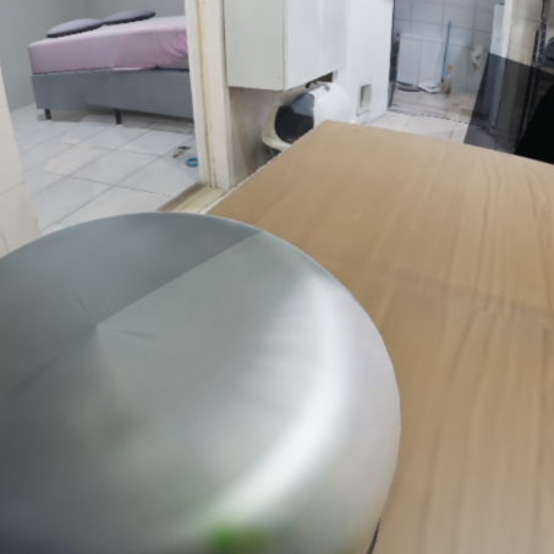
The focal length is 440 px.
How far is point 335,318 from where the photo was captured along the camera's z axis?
0.260 feet

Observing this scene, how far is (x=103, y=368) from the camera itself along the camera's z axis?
68mm

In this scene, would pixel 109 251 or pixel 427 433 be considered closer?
pixel 109 251

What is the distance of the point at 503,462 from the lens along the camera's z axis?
0.368 ft

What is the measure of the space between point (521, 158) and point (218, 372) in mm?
341

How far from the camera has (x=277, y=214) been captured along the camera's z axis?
23.4 centimetres

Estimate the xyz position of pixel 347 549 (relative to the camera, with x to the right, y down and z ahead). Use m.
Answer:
(0.010, 0.041, 0.056)

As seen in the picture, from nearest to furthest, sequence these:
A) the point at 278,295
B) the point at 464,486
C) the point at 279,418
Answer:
1. the point at 279,418
2. the point at 278,295
3. the point at 464,486

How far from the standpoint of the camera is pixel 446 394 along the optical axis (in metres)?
0.135

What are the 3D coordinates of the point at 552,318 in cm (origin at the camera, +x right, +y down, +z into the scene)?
(11.8, 1.9, 16.1)

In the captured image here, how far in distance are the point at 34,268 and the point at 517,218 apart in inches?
9.66

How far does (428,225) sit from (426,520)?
0.523 feet

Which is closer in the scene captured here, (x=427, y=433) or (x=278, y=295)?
(x=278, y=295)

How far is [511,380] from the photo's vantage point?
5.41 inches

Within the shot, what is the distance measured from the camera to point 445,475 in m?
0.112

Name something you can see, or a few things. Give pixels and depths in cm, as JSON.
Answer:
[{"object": "round metal container", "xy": [107, 482], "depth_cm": 5.2}]

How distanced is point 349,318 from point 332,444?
2.8 cm

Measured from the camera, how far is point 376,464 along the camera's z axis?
2.53 inches
